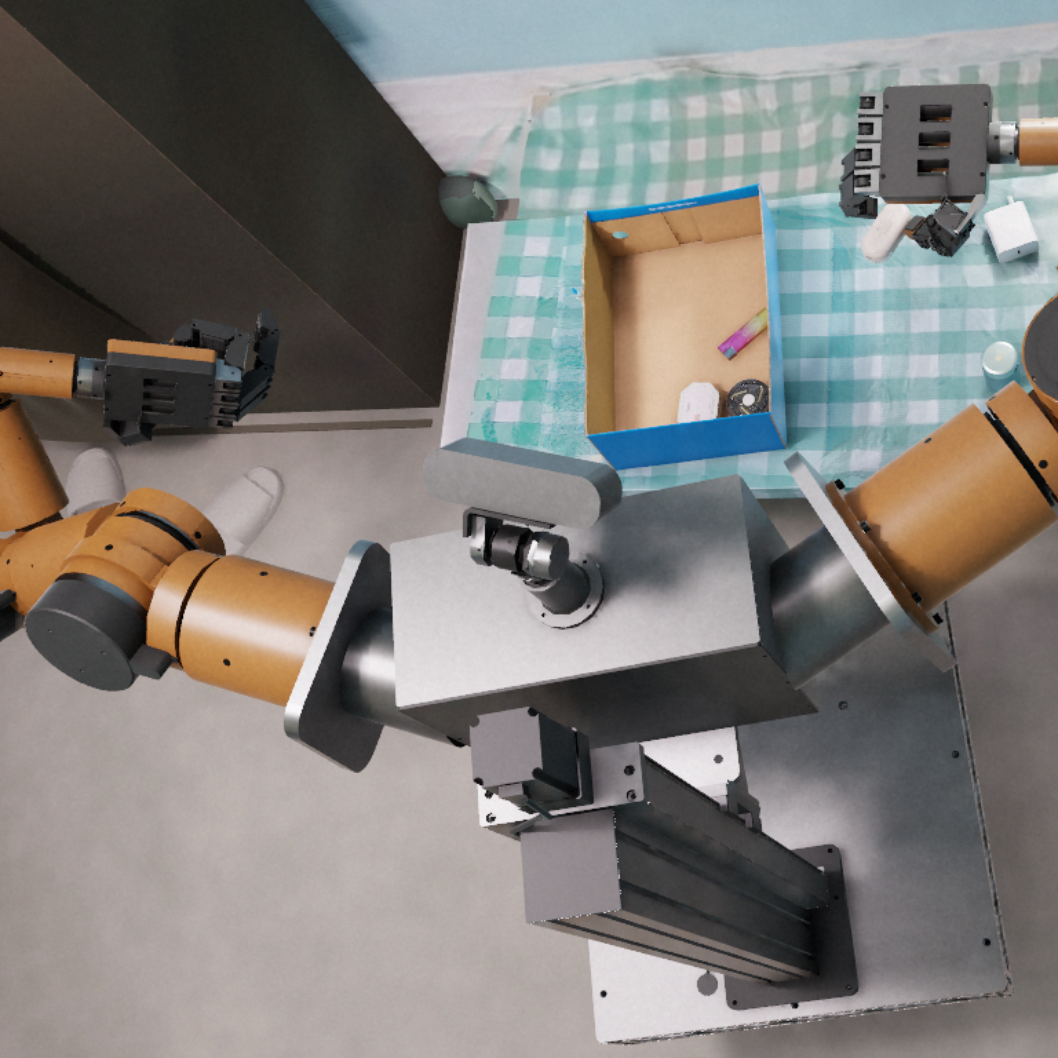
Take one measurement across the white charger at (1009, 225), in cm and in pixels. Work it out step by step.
Real span ~ 6.6 cm
Opposite edges: (1002, 206), (1020, 256)
Span in the image = sqrt((1020 - 1002)**2 + (256 - 206)**2) = 53 px
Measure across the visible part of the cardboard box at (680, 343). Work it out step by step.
Real span ~ 33.4 cm
Opposite edges: (672, 201), (688, 461)
Span in the image = sqrt((688 - 672)**2 + (461 - 201)**2) = 260 px
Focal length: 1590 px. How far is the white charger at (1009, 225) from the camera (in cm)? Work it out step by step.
Depth = focal length * real span / span in the image = 1590 * 6.6 / 53 = 198.0 cm
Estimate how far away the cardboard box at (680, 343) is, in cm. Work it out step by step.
Depth = focal length * real span / span in the image = 1590 * 33.4 / 260 = 204.3 cm
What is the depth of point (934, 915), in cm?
201.5
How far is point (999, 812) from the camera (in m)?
2.44
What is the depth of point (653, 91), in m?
2.58
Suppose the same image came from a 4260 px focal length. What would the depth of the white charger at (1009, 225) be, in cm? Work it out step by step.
Depth = focal length * real span / span in the image = 4260 * 6.6 / 53 = 530.5 cm
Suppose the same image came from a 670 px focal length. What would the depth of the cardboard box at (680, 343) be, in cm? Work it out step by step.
Depth = focal length * real span / span in the image = 670 * 33.4 / 260 = 86.1 cm
